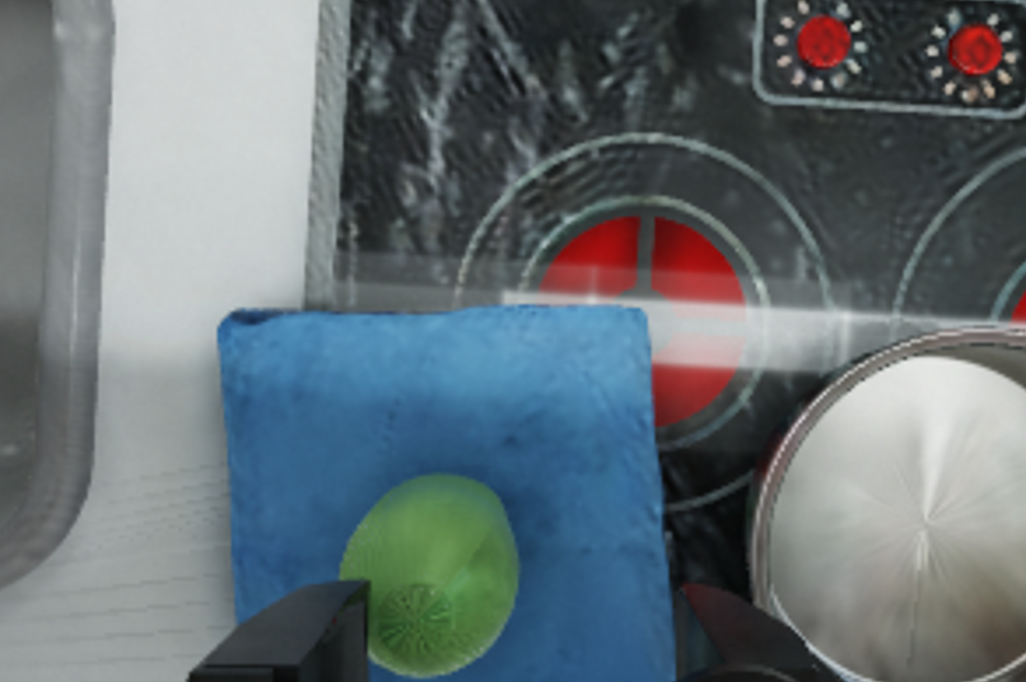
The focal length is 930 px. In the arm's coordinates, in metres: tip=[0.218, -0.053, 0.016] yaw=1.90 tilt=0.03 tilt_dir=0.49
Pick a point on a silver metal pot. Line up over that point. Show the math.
Silver metal pot: pixel (1006, 515)
Going straight down, the gripper lands at: (520, 564)
Error right in the picture ≈ 0.117 m
Error up in the picture ≈ 0.011 m
Picture right, in the arm's axes = (cos(yaw), sin(yaw)) = (cos(1.90), sin(1.90)) = (-0.323, 0.946)
Picture up, in the arm's axes = (-sin(yaw), cos(yaw)) = (-0.946, -0.323)
Move = error right × picture right + error up × picture up = 0.117 × (-0.323, 0.946) + 0.011 × (-0.946, -0.323) = (-0.048, 0.107) m
New position = tip + move = (0.218, -0.053) + (-0.048, 0.107) = (0.170, 0.054) m
Length of the move = √((-0.048)² + 0.107²) = 0.117 m
Already lined up (within 0.02 m)? 0.117 ≥ 0.02, so no
